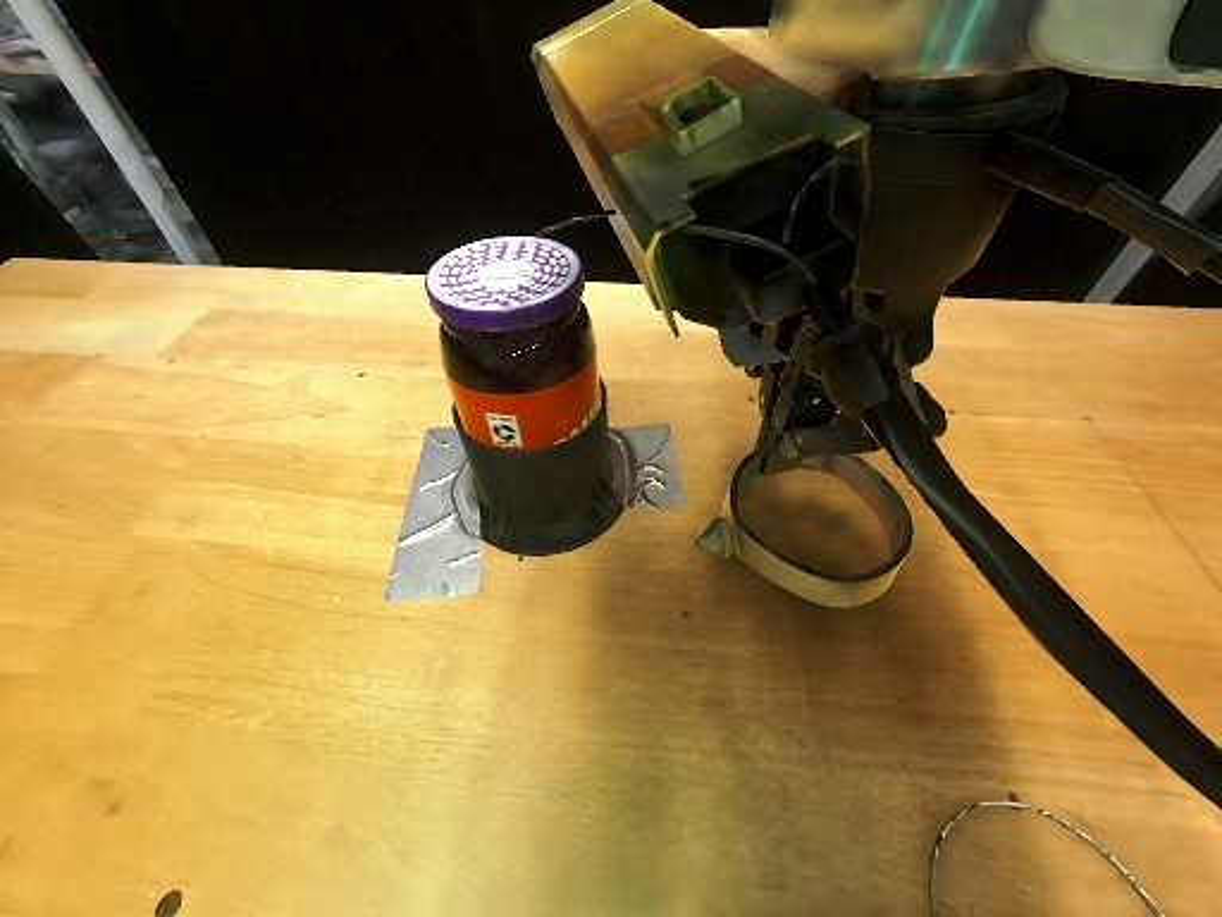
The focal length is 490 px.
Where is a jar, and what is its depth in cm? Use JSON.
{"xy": [509, 399], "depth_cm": 20.6}
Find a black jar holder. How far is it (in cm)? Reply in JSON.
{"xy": [454, 514], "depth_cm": 28.5}
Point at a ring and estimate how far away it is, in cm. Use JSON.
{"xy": [815, 586], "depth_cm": 21.3}
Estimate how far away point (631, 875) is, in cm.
18.1
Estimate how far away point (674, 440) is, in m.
0.323
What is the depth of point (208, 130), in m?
0.628
